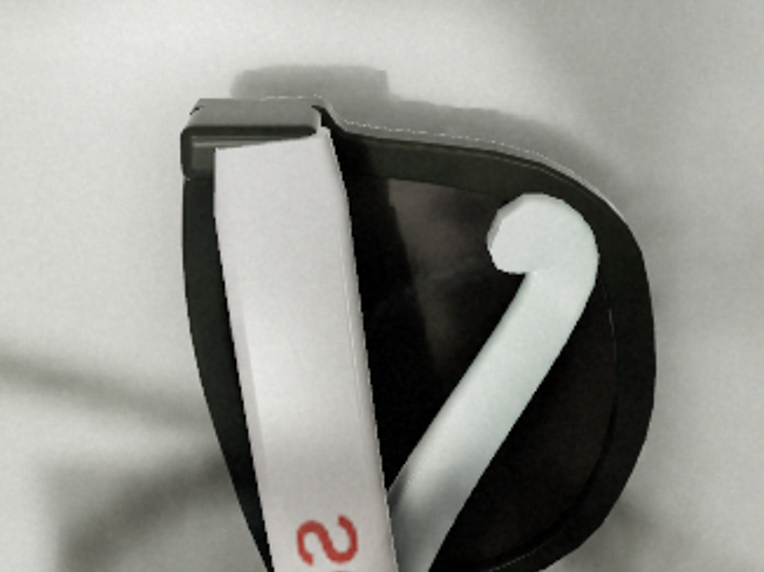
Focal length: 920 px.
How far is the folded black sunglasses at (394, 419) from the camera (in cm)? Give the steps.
Actual size: about 4.8 cm
Endpoints: (210, 419), (650, 419)
Size in the image = 650 - 210 = 440 px
Depth = focal length * actual size / size in the image = 920 * 4.8 / 440 = 10.0 cm
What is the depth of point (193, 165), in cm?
7.6
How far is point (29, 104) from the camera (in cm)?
9.3
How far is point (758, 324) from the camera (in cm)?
10.4
